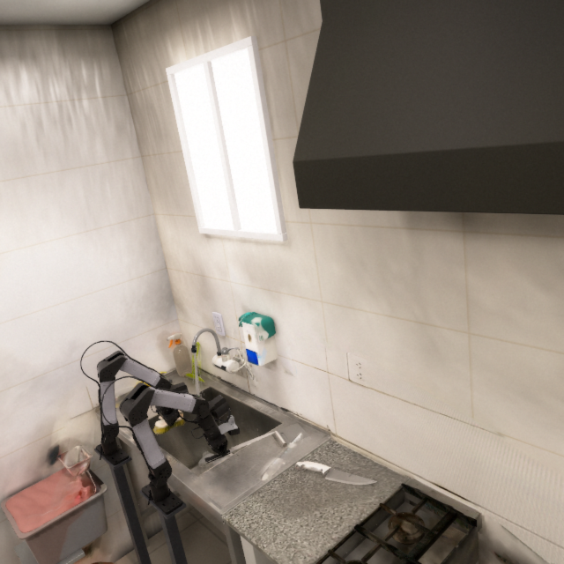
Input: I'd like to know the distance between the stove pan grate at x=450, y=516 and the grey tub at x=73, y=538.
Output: 5.4 feet
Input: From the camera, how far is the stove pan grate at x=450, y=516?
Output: 5.2 feet
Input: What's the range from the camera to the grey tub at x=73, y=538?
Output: 7.4 feet
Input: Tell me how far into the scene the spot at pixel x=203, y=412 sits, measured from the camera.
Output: 6.2 feet
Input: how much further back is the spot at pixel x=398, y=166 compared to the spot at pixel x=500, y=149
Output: 0.5 feet
